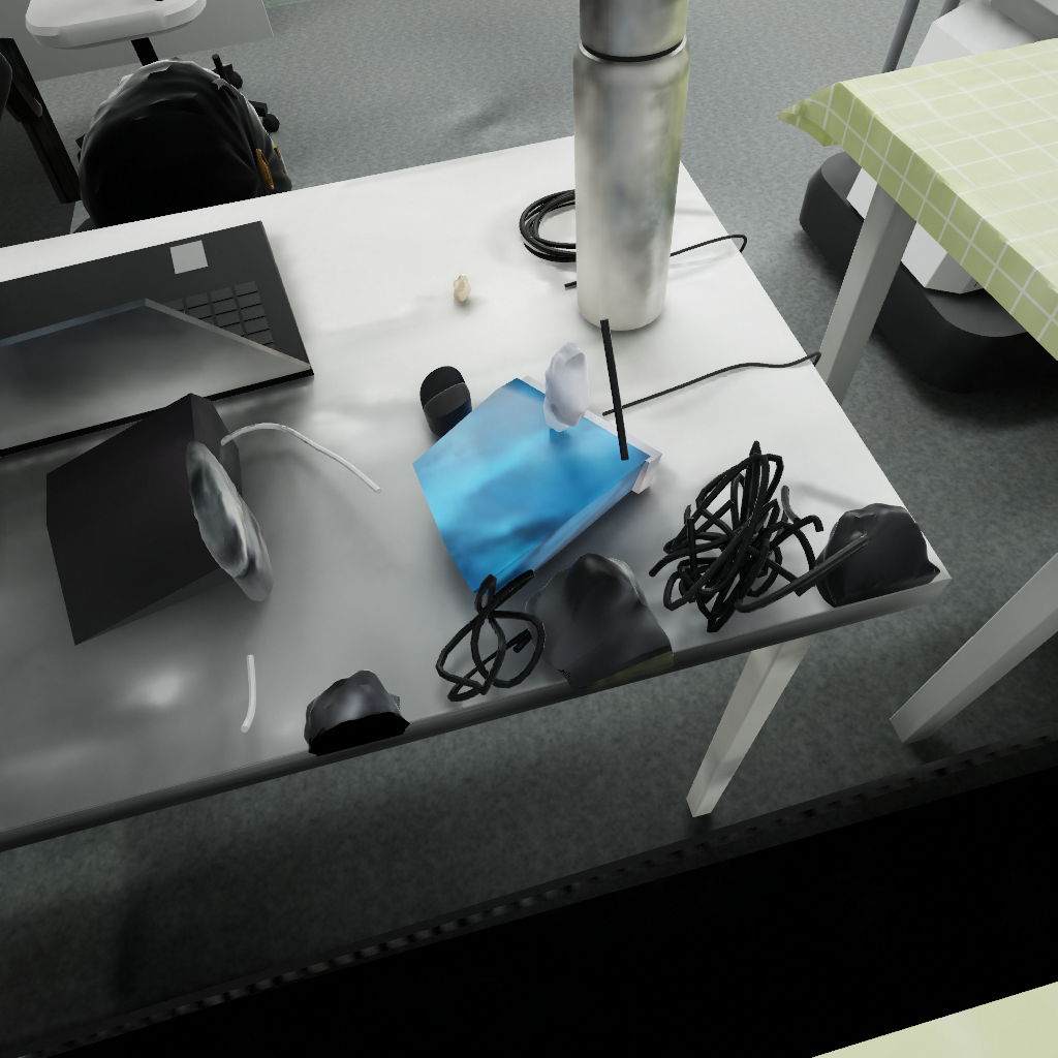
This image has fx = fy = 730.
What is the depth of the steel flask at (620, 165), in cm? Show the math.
Real span ~ 7.6 cm
Opposite edges: (574, 165), (679, 165)
Span in the image = 679 - 574 = 105 px
Depth = focal length * real span / span in the image = 730 * 7.6 / 105 = 52.8 cm
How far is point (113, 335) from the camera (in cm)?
39.6
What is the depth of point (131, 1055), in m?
1.00
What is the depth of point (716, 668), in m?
1.24
